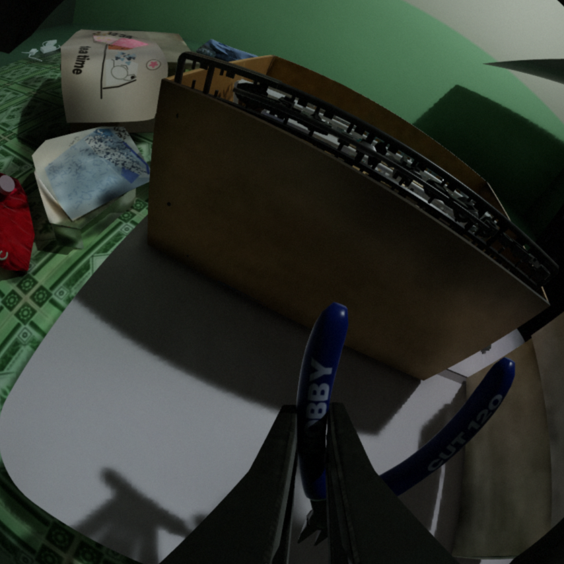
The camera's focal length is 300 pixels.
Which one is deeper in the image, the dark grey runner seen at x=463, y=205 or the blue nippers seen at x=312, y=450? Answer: The dark grey runner is further away.
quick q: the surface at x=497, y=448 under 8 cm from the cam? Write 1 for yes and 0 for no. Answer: 0
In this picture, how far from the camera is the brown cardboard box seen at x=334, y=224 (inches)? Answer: I'd estimate 6.8 in.
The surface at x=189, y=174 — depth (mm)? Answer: Maybe 185 mm.
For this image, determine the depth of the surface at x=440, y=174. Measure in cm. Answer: 13.5 cm or so.
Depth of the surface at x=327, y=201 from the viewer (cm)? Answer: 16.2 cm or so.
